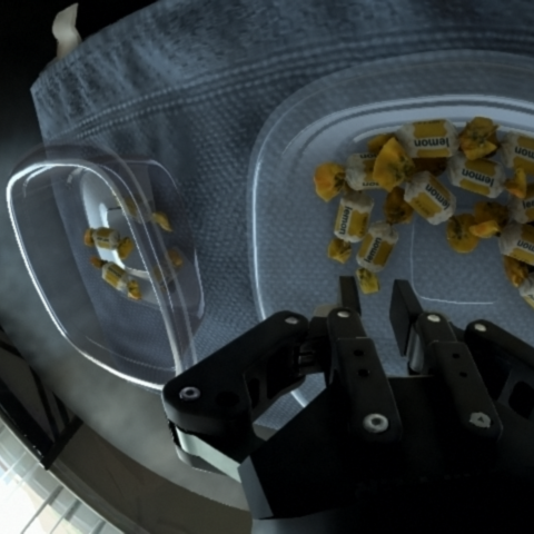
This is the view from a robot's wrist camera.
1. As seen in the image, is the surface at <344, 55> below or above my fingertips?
above
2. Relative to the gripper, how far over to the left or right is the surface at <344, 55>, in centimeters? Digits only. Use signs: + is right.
-1.5
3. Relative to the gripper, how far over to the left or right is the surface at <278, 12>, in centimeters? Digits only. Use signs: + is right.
-4.6
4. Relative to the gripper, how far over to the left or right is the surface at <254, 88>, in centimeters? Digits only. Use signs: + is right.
-6.0
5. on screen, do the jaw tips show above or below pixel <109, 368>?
above
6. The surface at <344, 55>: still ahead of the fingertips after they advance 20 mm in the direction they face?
no
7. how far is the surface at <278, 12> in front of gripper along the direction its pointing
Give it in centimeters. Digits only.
1.4
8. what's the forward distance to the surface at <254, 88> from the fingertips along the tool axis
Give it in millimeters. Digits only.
26
